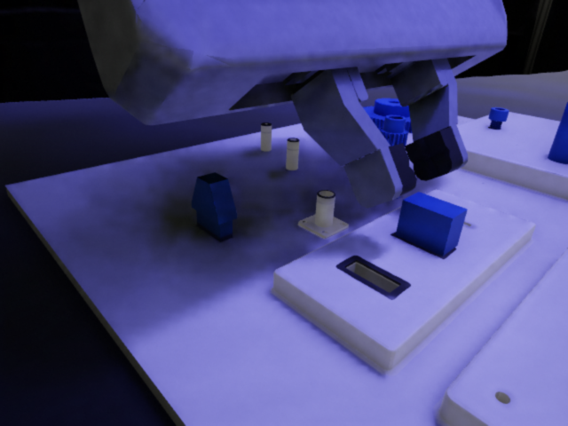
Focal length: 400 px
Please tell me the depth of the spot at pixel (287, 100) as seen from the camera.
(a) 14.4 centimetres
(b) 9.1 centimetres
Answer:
(a) 14.4 centimetres
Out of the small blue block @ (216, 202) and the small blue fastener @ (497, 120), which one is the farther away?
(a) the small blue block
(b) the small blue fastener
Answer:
(b) the small blue fastener
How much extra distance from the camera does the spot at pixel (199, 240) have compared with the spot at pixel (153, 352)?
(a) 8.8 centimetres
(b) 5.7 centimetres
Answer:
(b) 5.7 centimetres
